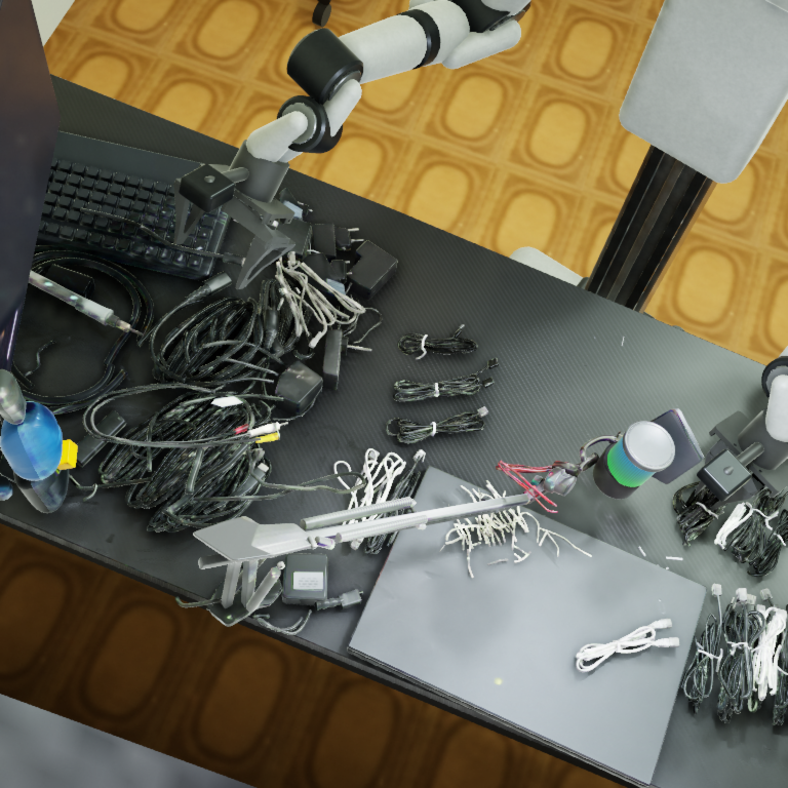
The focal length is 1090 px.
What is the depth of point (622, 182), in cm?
250.7
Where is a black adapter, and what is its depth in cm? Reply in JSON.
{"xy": [304, 389], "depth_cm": 132.9}
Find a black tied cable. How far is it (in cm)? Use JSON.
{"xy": [696, 513], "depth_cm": 131.4}
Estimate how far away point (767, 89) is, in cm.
120.1
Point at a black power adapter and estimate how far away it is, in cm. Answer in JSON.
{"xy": [311, 578], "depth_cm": 123.3}
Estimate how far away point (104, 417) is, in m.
1.331
